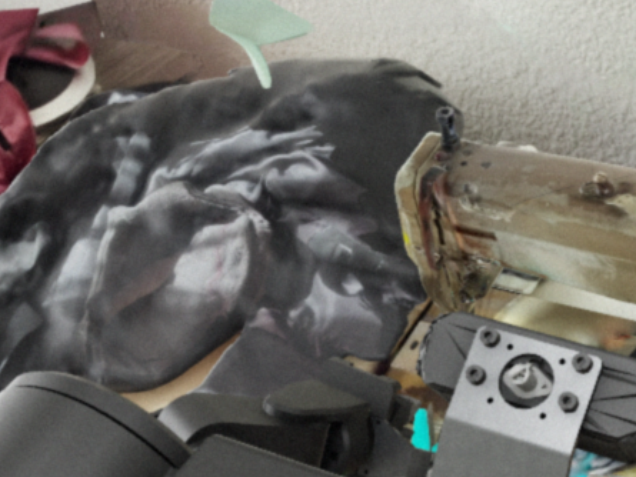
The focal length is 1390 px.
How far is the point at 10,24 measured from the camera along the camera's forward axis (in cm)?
168.2

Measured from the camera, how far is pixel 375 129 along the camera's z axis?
138.0cm

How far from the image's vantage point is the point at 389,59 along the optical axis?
1477mm

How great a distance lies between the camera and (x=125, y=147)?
141.7 centimetres

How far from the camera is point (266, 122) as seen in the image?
1.408m

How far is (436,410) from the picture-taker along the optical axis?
1205 mm

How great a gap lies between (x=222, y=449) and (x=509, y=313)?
0.762 metres

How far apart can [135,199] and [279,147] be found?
15.7 cm

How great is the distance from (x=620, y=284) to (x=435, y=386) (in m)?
0.571

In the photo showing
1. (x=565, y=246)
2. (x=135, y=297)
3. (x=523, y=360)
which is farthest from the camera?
(x=135, y=297)

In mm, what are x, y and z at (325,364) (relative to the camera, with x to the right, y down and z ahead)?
(5, 96, 1062)

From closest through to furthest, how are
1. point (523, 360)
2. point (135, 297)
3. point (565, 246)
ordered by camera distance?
point (523, 360), point (565, 246), point (135, 297)

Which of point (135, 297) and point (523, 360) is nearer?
point (523, 360)

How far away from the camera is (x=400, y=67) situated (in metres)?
1.465

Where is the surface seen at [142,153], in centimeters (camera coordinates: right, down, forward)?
(-17.3, -8.4, 141.9)

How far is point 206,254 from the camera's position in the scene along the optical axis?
1.335 meters

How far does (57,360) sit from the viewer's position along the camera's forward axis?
4.308 ft

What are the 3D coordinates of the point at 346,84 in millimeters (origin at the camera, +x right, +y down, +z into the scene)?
(29, -153, 1401)

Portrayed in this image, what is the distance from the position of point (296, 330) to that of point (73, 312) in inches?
8.25

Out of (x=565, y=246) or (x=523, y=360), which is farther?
(x=565, y=246)

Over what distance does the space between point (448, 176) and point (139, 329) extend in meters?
0.365

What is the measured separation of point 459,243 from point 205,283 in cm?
30.0
